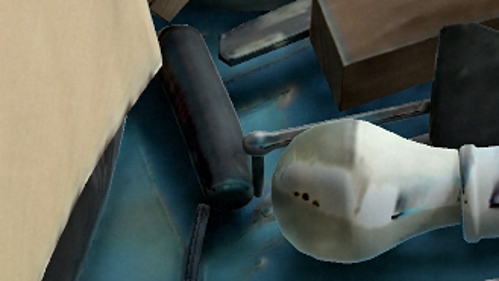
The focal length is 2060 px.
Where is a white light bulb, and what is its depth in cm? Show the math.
Pixel: (345, 205)
Edge pixels: (271, 190), (460, 190)
Apparent span = 460 - 271 = 189 px
Real span ≈ 7.5 cm
Depth = focal length × real span / apparent span = 2060 × 7.5 / 189 = 81.7 cm
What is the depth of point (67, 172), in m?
0.690
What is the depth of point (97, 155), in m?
0.715
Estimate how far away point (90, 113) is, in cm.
70.9
